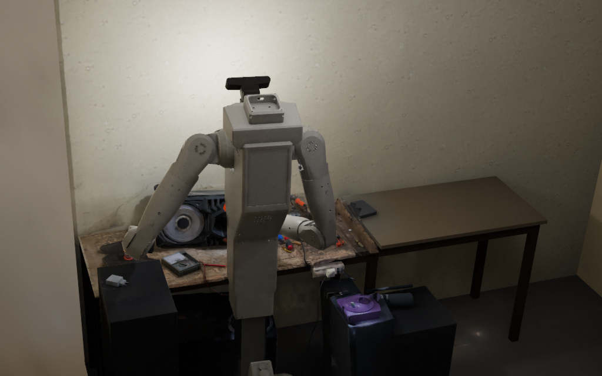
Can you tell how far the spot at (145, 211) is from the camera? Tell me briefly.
The spot at (145, 211) sits 3.41 m from the camera.
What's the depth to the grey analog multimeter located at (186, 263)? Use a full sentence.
The grey analog multimeter located at (186, 263) is at a depth of 4.15 m.
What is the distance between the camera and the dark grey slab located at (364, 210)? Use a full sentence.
The dark grey slab located at (364, 210) appears at a camera distance of 4.64 m.
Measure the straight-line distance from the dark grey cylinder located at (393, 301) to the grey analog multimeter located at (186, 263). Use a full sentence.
Measured point to point, the dark grey cylinder located at (393, 301) and the grey analog multimeter located at (186, 263) are 1.03 m apart.
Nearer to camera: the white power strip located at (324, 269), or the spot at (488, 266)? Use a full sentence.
Comparing how far the white power strip located at (324, 269) and the spot at (488, 266) are from the camera, the nearer is the white power strip located at (324, 269).
